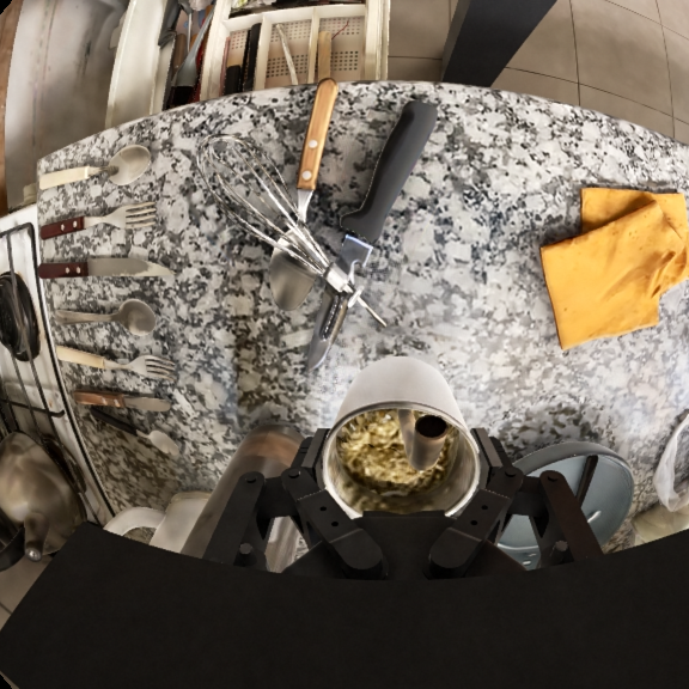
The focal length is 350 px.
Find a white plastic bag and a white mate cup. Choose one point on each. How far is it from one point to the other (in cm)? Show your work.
White plastic bag: at (678, 504), depth ≈ 30.9 cm
White mate cup: at (410, 388), depth ≈ 16.7 cm
Gap across the image ≈ 38.8 cm
Depth gap = 30.9 - 16.7 = 14.2 cm
Total distance = √(gap across the image² + depth gap²) = √(38.8² + 14.2²) = 41.3 cm
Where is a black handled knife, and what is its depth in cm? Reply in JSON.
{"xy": [403, 152], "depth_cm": 21.4}
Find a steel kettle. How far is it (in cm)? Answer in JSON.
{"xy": [40, 489], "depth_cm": 28.0}
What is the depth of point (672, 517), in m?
0.321
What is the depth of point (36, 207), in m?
0.236
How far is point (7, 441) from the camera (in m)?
0.282
